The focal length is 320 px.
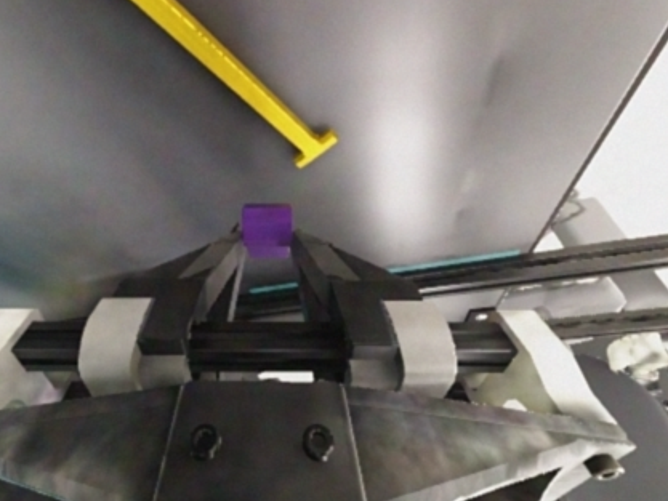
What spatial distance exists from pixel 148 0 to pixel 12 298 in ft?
1.055

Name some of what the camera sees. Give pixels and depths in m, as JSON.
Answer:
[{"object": "purple toy lever", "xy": [276, 221], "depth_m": 0.138}]

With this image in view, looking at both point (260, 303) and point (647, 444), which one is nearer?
point (260, 303)

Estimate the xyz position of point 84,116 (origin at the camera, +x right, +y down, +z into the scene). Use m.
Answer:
(-0.120, -0.064, 0.133)

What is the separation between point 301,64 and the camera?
0.442 ft

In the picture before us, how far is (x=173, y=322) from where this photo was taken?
72mm

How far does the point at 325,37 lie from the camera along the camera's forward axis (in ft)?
0.421

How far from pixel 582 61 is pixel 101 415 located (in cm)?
20.7

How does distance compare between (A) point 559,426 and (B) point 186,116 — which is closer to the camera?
(A) point 559,426

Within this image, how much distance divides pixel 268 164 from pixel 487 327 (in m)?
0.128

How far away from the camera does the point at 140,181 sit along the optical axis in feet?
0.555

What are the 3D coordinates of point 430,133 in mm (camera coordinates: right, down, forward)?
(44, -59, 175)

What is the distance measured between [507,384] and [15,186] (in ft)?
0.826

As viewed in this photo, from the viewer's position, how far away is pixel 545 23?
0.464ft

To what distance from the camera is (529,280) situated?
28.9cm

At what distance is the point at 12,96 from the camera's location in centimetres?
11.9

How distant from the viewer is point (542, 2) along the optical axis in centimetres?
13.5

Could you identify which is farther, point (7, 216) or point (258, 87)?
point (7, 216)
